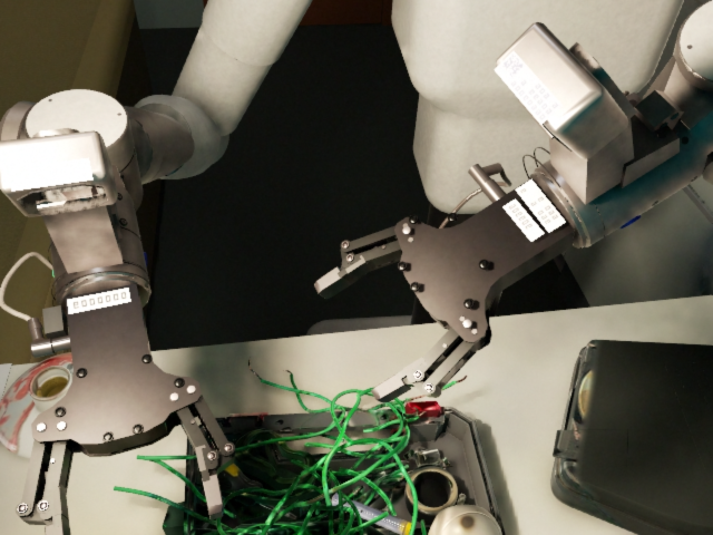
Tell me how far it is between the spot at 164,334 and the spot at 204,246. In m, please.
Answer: 0.361 m
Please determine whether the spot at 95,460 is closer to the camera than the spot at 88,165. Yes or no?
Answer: no
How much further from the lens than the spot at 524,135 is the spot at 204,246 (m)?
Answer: 1.273 m
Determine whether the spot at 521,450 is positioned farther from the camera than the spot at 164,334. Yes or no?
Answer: no
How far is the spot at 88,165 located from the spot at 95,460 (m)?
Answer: 0.455 m
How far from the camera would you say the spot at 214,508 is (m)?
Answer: 0.324 m
